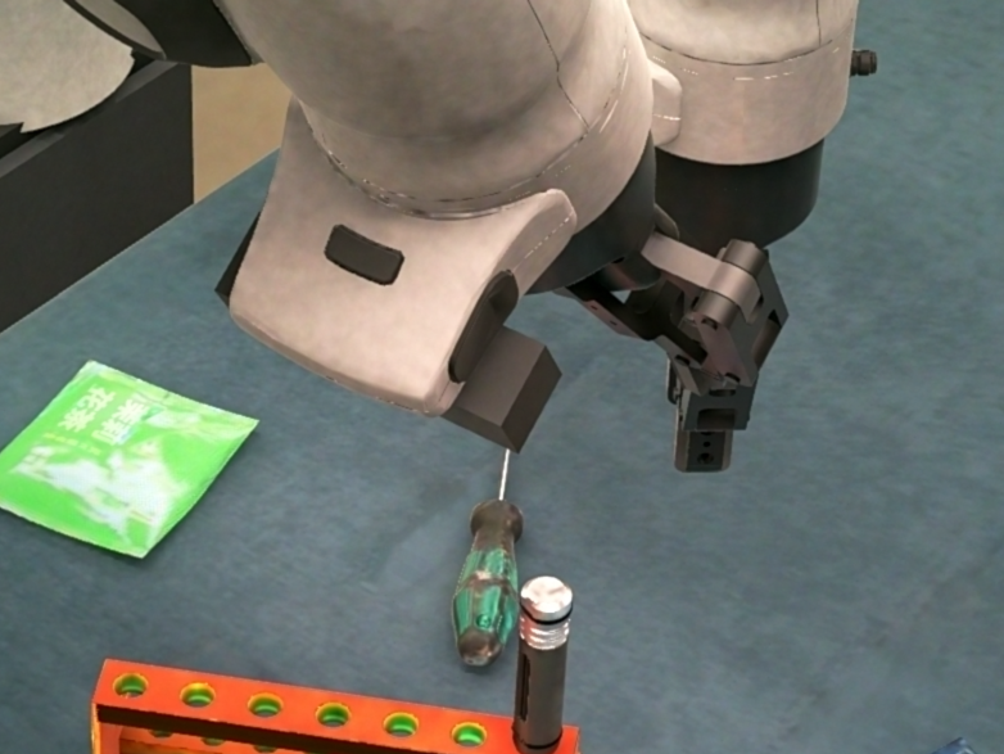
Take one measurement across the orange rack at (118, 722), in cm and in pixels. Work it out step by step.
Actual span ≈ 18.0 cm
Opposite edges: (92, 740), (579, 740)
Span in pixels = 579 − 92 = 487 px
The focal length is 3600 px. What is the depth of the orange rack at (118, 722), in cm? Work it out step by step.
Depth = focal length × actual span ÷ span in pixels = 3600 × 18.0 ÷ 487 = 133.1 cm
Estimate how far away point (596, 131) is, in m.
0.919
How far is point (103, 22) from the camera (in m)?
0.914
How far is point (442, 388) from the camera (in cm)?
93.3
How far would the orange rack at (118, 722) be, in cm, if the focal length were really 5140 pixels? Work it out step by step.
Depth = focal length × actual span ÷ span in pixels = 5140 × 18.0 ÷ 487 = 190.0 cm
